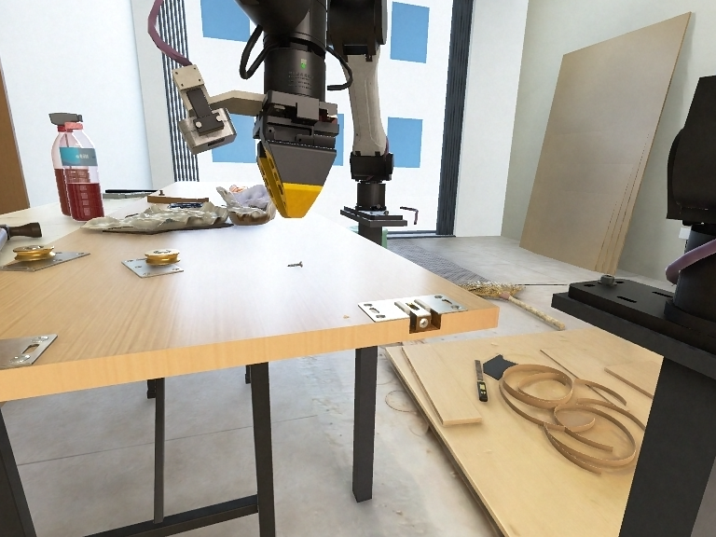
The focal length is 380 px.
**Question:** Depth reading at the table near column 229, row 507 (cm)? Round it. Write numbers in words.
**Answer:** Sixty-eight centimetres

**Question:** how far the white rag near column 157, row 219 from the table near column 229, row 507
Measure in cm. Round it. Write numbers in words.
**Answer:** Fifty-one centimetres

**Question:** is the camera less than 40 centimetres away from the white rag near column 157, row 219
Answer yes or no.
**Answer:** No

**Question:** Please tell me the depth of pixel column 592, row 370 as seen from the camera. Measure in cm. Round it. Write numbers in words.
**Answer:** One hundred fifty-nine centimetres

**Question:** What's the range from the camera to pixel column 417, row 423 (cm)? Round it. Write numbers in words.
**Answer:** One hundred thirty-three centimetres

